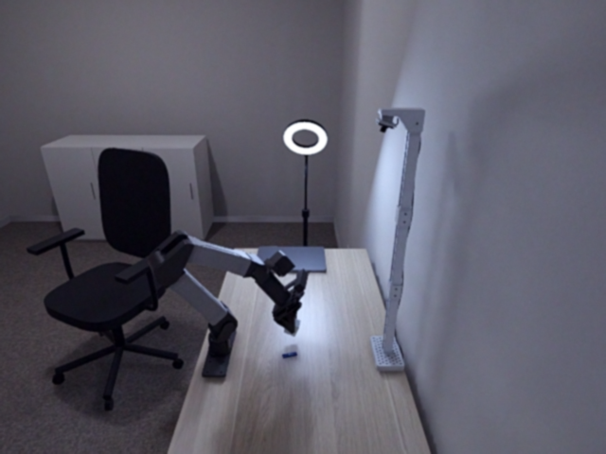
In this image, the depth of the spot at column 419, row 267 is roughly 1.09 metres.
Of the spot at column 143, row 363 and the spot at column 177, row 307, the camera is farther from the spot at column 177, row 307.
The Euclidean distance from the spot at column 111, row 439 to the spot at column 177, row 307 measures 0.95 metres.
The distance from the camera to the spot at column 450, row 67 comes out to 0.87 metres.
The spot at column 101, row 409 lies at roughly 1.87 metres from the camera.
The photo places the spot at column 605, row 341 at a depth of 0.43 metres.
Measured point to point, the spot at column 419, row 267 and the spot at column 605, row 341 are 0.66 metres apart.
